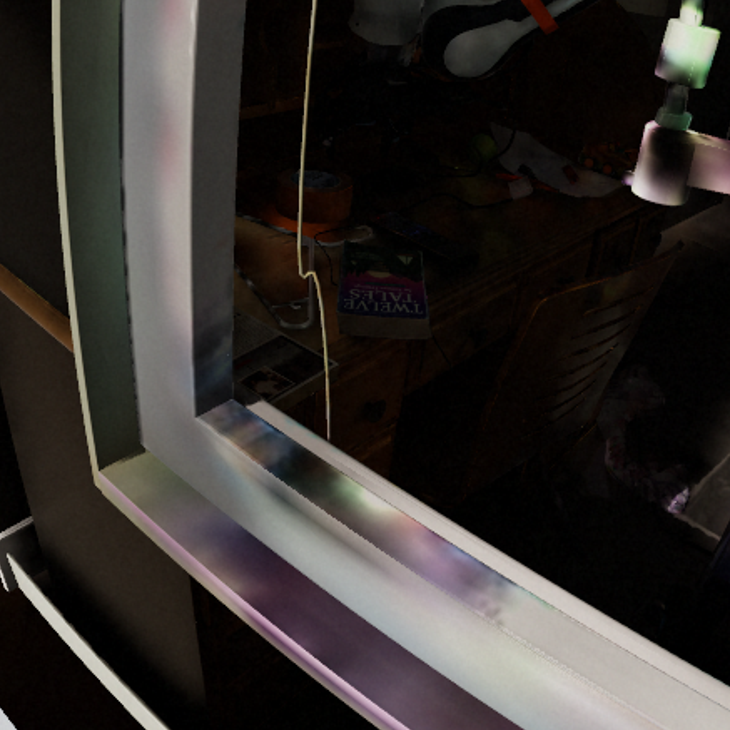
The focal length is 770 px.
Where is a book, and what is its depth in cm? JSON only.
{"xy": [376, 274], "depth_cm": 93.0}
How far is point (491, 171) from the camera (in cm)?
143.0
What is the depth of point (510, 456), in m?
1.160
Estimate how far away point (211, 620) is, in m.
0.895
